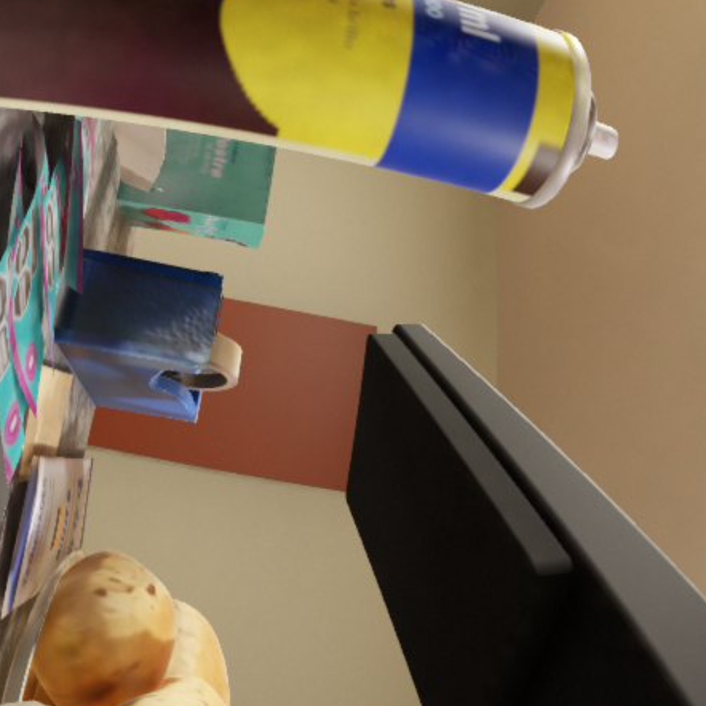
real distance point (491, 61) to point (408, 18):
2.7cm
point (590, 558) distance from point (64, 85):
18.8cm
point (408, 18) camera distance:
17.6cm
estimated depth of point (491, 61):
18.0cm
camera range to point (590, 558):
3.9cm
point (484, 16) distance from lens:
18.6cm
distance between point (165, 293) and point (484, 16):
28.8cm
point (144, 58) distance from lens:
16.7cm
